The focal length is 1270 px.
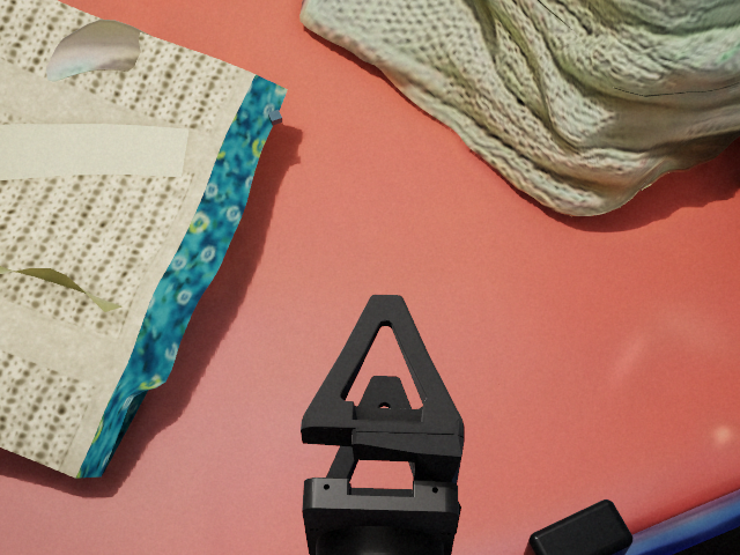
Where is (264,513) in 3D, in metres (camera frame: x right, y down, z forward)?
(-0.077, 0.172, 0.923)

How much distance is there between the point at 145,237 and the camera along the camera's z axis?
3.178ft

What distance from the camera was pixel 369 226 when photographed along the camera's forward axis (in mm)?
1044

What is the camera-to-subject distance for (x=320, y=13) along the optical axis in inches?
44.48

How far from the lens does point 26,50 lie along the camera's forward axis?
1.027 m

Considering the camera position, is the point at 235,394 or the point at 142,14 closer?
the point at 235,394

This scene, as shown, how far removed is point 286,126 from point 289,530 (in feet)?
1.179

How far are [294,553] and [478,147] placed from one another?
37.6 centimetres

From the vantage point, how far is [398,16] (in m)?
1.110

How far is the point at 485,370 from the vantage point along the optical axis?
979 millimetres

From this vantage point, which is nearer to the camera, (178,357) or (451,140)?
(178,357)

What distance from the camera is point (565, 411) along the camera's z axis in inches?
37.90

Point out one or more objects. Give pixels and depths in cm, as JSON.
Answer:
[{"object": "heaped bag", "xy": [542, 117], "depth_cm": 102.2}, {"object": "flat bag", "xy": [117, 51], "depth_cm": 102.8}]

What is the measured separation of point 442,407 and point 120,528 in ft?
1.515

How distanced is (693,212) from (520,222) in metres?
0.144

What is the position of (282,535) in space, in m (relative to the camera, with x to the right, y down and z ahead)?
(-0.063, 0.187, 0.915)

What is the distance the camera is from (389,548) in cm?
53.7

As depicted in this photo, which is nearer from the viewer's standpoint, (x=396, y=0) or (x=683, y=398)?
(x=683, y=398)
